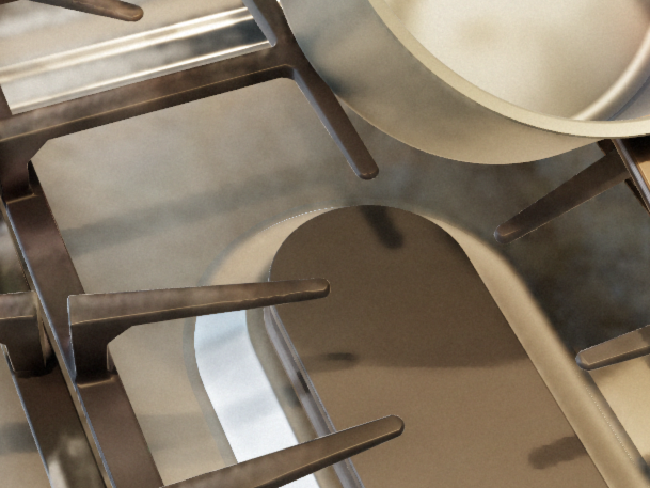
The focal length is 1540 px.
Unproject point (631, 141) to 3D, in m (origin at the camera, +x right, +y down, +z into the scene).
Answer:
(0.090, -0.030, 0.451)

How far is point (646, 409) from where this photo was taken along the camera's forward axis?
1.728ft

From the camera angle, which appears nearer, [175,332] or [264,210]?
[175,332]

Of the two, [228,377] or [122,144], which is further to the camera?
[122,144]

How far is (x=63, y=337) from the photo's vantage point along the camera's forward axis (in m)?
0.478

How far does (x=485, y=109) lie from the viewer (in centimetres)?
42.9

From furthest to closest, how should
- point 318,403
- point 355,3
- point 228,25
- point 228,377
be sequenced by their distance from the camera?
point 228,25 → point 228,377 → point 318,403 → point 355,3

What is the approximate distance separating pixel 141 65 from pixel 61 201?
7.6 centimetres

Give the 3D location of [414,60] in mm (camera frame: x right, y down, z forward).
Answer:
(26, -52, 438)

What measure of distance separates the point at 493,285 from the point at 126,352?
13.2 cm

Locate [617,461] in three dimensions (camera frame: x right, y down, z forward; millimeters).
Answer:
(97, 72, 507)

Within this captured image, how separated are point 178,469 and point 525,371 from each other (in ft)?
0.387

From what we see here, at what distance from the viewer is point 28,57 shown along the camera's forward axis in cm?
61.3

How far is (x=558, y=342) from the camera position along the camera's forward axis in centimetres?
54.4

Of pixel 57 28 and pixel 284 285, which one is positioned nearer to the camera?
pixel 284 285

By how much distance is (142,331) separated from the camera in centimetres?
54.2

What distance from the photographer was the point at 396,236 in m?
0.533

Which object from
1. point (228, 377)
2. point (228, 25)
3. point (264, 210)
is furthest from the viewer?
point (228, 25)

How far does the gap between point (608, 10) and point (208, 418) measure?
0.665 ft

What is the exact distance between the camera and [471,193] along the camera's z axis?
1.932 ft

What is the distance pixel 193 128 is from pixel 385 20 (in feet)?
0.642

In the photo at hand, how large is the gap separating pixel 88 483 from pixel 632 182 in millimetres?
212

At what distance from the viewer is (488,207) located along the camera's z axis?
0.585 metres
